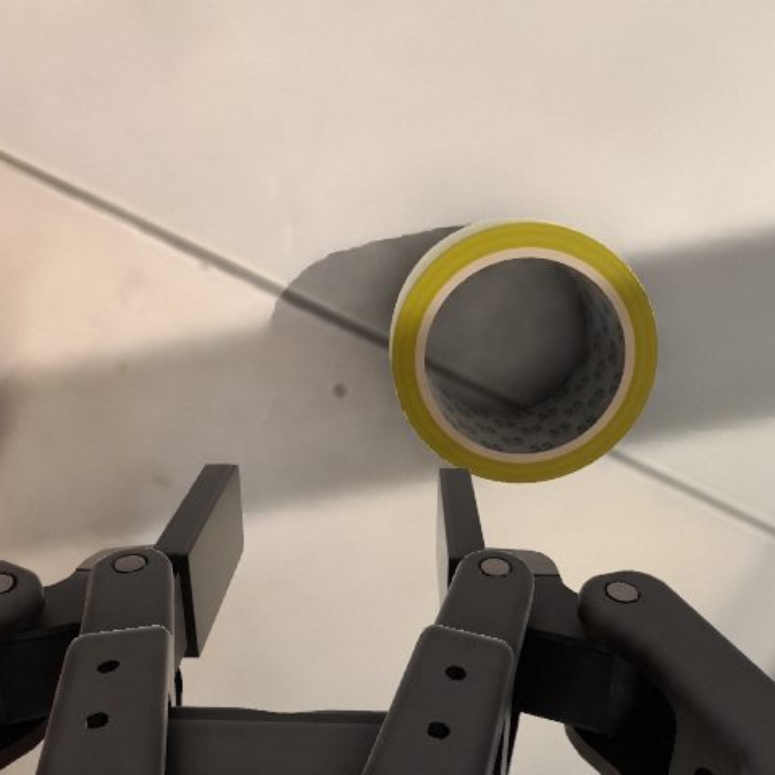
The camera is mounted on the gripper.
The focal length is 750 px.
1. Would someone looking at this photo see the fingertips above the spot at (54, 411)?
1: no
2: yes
1: no
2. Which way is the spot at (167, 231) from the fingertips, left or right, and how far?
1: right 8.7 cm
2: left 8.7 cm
2: left 8.7 cm
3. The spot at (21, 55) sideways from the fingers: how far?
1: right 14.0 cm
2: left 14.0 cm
2: left 14.0 cm
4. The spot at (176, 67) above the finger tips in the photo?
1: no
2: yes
2: yes
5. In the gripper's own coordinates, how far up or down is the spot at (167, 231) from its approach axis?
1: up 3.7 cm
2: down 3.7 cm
1: up 3.7 cm
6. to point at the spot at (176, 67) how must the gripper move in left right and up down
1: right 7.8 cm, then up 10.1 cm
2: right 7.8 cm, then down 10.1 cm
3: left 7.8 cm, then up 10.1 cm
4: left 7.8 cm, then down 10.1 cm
3: left 7.8 cm, then up 10.1 cm
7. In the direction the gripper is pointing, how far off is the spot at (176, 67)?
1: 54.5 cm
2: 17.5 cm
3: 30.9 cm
2: 17.5 cm
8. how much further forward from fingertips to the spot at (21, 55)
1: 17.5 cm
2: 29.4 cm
1: 17.5 cm
